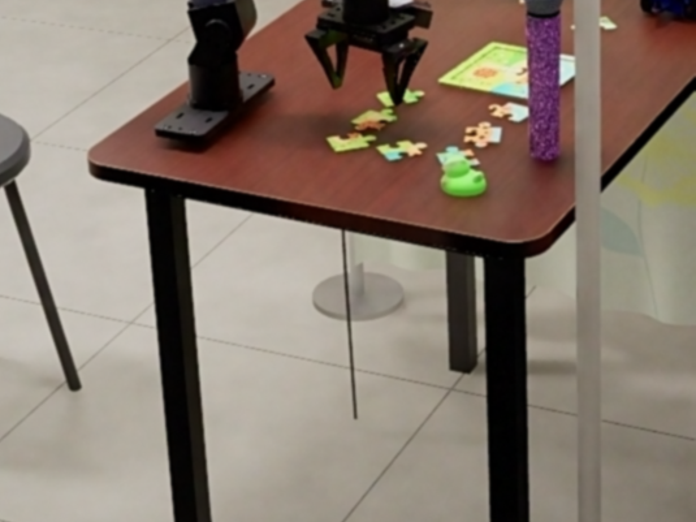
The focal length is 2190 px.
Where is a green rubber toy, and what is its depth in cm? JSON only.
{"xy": [465, 184], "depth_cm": 245.9}
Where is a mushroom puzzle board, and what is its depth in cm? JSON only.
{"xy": [504, 78], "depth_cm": 275.8}
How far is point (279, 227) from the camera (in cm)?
411.2
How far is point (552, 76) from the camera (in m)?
2.49
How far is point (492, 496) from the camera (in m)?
2.56
